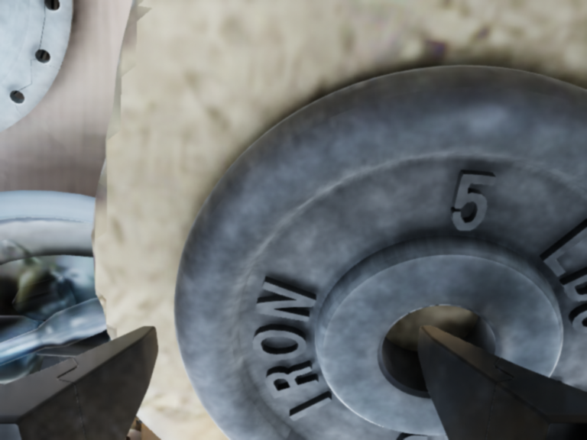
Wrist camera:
Operator: Along the viewing direction, how far away is pixel [575, 105]?
Robot: 132 mm
Operator: Along the viewing direction, how far away is pixel [202, 437]?
Robot: 220 mm
Operator: Along the viewing direction, how far away is pixel [230, 425]?
Robot: 186 mm
Operator: Along the viewing direction, how far away is pixel [402, 204]?
Robot: 152 mm
